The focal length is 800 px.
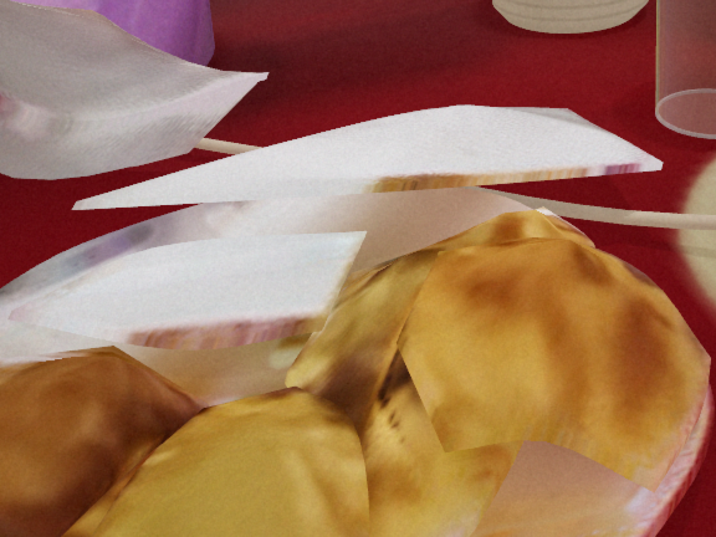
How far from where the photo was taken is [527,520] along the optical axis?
0.616 feet

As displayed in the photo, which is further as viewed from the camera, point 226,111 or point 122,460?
point 226,111

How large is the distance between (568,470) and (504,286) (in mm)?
49

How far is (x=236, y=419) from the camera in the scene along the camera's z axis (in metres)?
0.211

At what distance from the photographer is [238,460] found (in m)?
0.185

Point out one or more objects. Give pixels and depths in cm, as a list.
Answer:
- beige cable (578,211): 29.3 cm
- white sheet (348,149): 29.4 cm
- fritter (583,392): 18.9 cm

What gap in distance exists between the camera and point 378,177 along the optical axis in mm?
271

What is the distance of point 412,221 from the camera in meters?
0.289

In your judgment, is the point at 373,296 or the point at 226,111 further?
the point at 226,111

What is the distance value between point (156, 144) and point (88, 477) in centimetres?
13.1

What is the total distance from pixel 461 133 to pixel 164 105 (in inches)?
4.15

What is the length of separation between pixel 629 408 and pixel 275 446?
0.084 meters

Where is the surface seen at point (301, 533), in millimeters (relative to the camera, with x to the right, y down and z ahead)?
(-12, 56, 170)

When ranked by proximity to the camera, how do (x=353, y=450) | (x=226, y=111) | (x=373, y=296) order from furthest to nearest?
(x=226, y=111)
(x=373, y=296)
(x=353, y=450)

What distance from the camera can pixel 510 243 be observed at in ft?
0.739

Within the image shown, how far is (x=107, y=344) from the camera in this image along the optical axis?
0.253m

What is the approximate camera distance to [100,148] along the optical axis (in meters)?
0.266

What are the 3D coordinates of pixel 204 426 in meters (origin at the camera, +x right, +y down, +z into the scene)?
(-0.040, 0.041, 0.211)
